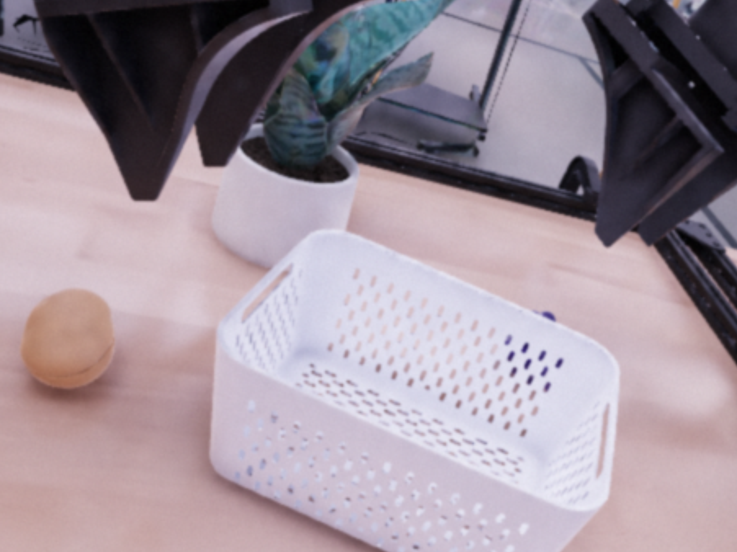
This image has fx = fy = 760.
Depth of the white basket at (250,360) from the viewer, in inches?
16.1
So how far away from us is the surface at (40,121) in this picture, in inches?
25.5
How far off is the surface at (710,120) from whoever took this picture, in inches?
18.0
